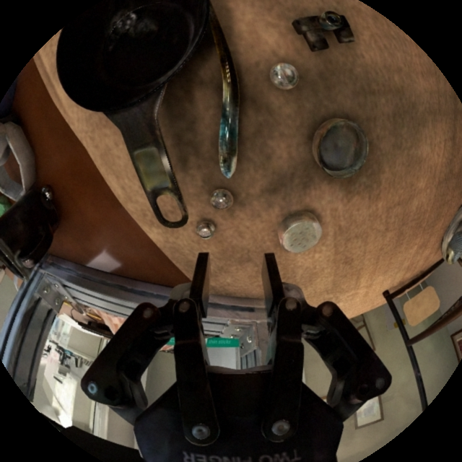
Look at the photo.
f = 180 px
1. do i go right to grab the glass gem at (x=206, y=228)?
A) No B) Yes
A) No
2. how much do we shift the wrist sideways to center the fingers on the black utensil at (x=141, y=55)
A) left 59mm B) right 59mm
A) left 59mm
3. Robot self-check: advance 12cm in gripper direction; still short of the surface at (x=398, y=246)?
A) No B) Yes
A) No
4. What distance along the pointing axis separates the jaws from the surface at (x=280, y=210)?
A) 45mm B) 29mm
A) 45mm
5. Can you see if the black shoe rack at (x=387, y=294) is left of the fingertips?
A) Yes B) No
B) No
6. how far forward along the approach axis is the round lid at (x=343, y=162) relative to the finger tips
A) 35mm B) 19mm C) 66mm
A) 35mm
